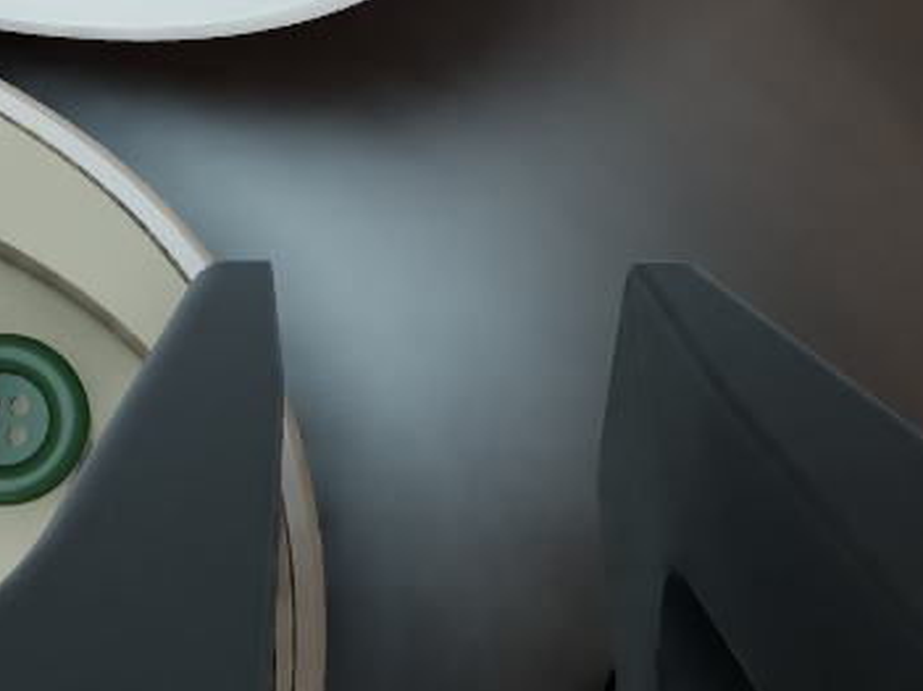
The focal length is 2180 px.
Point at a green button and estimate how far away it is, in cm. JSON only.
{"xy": [61, 419], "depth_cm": 13.9}
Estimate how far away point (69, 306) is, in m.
0.142
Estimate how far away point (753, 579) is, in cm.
7.9
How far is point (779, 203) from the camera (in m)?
0.177
